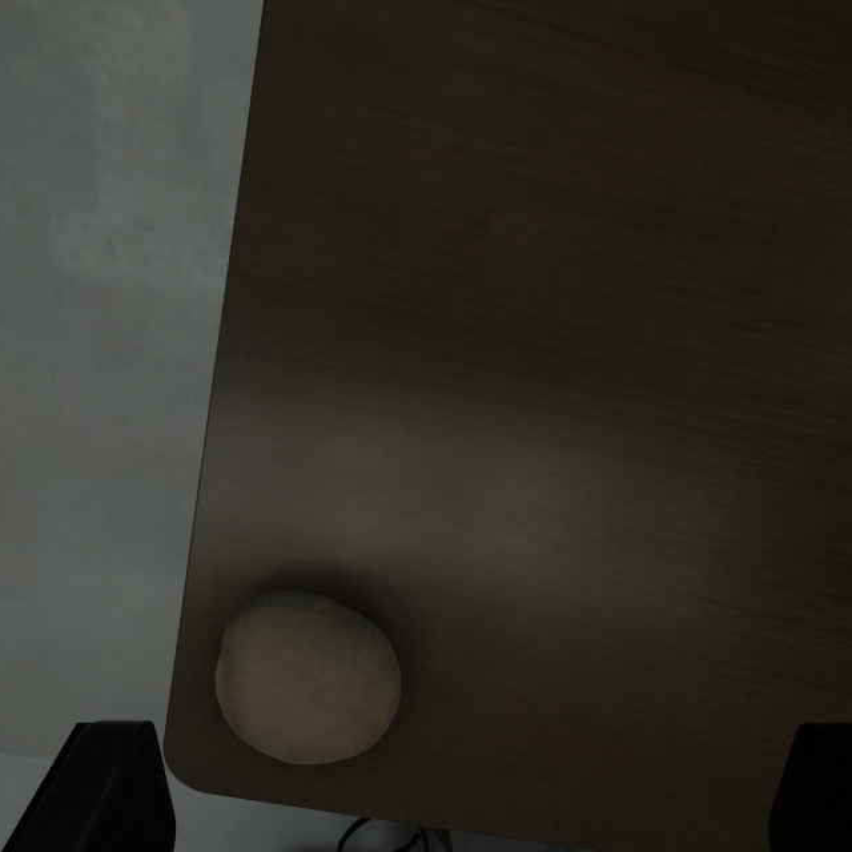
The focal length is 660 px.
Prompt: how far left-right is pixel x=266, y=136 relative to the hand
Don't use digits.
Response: forty-nine millimetres to the left

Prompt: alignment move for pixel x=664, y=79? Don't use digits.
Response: sixty-one millimetres to the right / eighty-five millimetres up

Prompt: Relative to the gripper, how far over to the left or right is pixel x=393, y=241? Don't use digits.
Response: fourteen millimetres to the left

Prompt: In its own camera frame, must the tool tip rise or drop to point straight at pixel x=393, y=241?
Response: up

